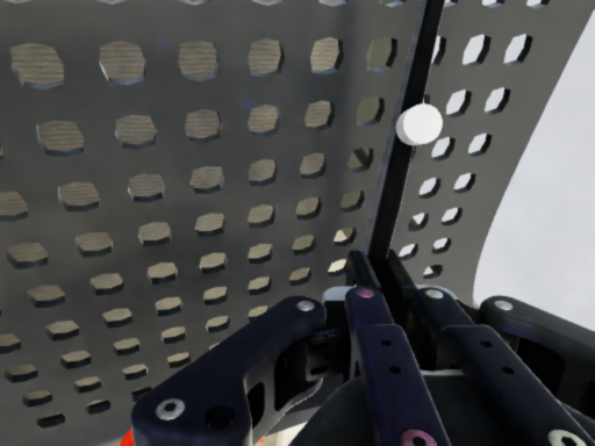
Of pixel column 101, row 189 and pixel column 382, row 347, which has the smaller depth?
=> pixel column 382, row 347
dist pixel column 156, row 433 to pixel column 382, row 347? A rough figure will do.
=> 0.05 metres
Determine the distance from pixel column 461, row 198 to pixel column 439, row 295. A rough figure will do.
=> 0.11 metres
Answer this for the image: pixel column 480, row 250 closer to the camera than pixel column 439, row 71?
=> no
